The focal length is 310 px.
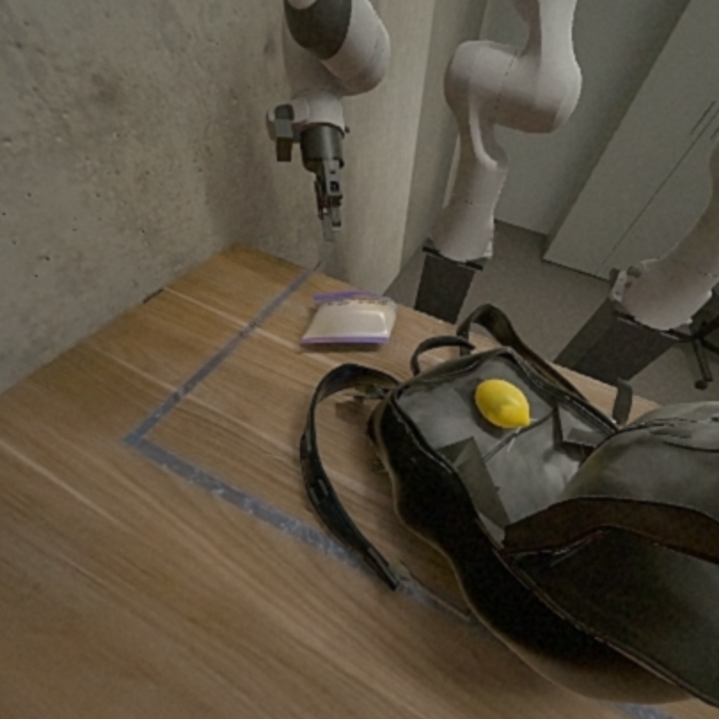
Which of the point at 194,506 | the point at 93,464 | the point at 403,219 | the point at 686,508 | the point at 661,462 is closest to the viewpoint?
the point at 686,508

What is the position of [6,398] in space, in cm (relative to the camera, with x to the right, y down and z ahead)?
(-52.5, 6.3, 52.1)

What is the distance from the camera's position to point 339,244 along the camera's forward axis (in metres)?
1.288

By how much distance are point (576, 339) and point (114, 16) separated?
3.840ft

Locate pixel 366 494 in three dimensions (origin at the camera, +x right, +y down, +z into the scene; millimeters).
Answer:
(17, 194, 430)

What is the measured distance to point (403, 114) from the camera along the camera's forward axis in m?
1.366

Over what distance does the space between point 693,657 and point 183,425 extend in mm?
583

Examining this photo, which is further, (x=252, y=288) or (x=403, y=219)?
(x=403, y=219)

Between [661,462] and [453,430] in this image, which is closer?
[661,462]

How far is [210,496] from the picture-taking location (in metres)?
0.430

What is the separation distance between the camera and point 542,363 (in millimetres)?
545

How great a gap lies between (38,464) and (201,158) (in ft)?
1.937

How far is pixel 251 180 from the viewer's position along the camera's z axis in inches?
30.88

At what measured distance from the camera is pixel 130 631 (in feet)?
1.127

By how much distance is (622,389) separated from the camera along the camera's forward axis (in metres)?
0.547

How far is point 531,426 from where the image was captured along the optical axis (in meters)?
0.421

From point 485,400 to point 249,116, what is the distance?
0.782 metres
